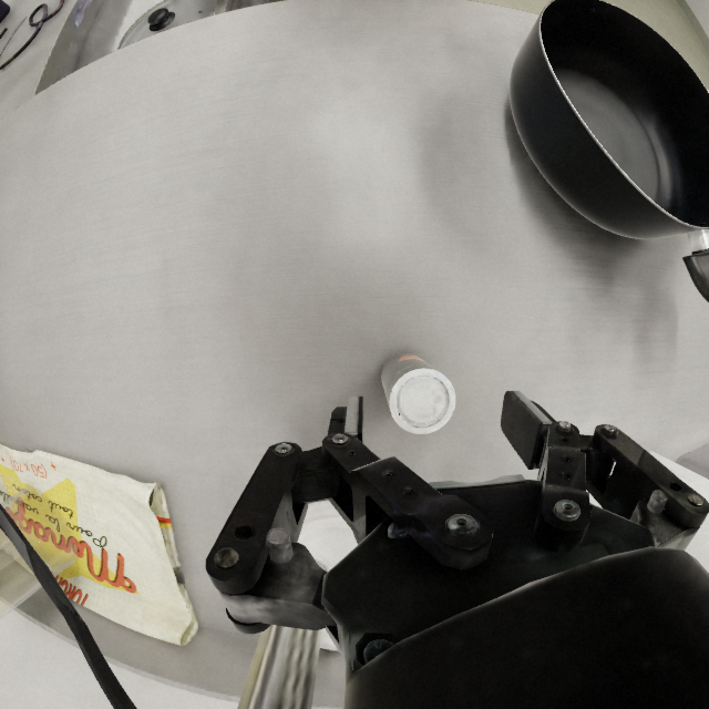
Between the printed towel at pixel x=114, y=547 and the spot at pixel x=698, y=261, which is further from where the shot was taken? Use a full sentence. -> Seen from the camera, of the spot at pixel x=698, y=261 and the printed towel at pixel x=114, y=547 the further one is the printed towel at pixel x=114, y=547.
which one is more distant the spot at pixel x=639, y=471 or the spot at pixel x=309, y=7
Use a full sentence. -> Of the spot at pixel x=639, y=471 and the spot at pixel x=309, y=7, the one farther from the camera is the spot at pixel x=309, y=7.
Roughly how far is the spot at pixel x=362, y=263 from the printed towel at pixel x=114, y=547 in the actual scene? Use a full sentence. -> The actual distance between the spot at pixel x=362, y=263 and the printed towel at pixel x=114, y=547 is close to 17.6 inches.
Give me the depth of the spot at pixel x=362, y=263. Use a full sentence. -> The picture puts the spot at pixel x=362, y=263 at a depth of 11.2 inches.
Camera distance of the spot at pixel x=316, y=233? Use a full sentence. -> The spot at pixel x=316, y=233 has a depth from the camera of 11.1 inches.
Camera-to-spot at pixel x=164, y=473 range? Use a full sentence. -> The spot at pixel x=164, y=473 is at a depth of 12.2 inches.
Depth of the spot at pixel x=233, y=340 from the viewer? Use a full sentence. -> The spot at pixel x=233, y=340 lies at roughly 11.6 inches from the camera.
